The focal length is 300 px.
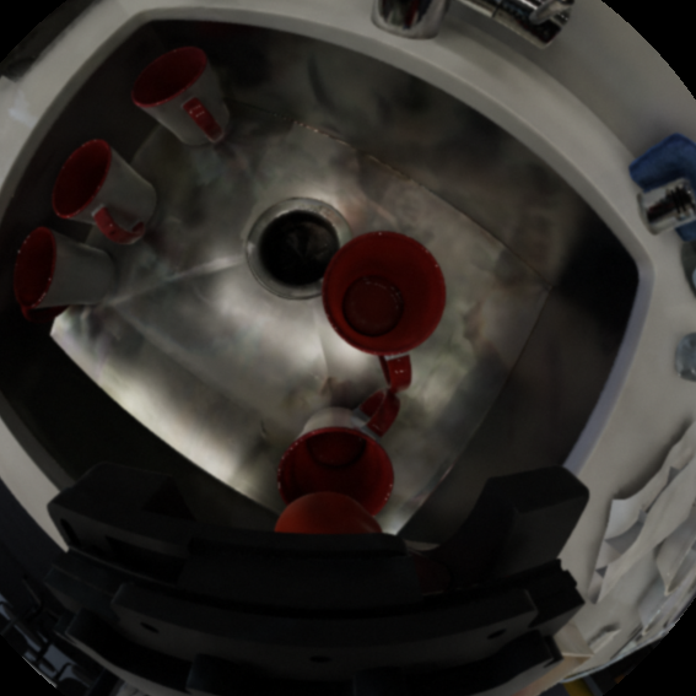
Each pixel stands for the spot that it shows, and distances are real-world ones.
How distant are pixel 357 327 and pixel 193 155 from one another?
301 millimetres

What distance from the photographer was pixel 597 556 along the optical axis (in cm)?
17.0

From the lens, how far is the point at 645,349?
15.7cm

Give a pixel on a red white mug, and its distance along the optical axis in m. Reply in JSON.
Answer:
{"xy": [360, 300], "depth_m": 0.313}

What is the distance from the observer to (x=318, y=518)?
116mm

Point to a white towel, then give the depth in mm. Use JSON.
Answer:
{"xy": [620, 529], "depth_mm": 155}

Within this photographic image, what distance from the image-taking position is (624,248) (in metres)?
0.17

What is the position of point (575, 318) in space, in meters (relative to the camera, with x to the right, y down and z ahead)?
(0.234, -0.030, 0.250)

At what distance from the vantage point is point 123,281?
0.981 feet

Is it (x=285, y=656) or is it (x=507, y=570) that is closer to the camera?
(x=285, y=656)

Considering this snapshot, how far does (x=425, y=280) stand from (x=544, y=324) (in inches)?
7.12

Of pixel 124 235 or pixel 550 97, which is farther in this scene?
pixel 124 235

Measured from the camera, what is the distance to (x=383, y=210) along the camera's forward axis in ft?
1.01

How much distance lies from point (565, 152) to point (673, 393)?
0.767ft

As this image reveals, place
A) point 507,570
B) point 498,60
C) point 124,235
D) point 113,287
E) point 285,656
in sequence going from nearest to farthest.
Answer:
point 285,656 → point 507,570 → point 498,60 → point 124,235 → point 113,287

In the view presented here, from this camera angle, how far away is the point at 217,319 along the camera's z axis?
313mm

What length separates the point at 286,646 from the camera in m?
0.02

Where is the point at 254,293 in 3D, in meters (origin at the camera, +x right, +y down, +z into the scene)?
(-0.101, -0.059, 0.316)

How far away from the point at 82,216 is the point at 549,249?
0.48m
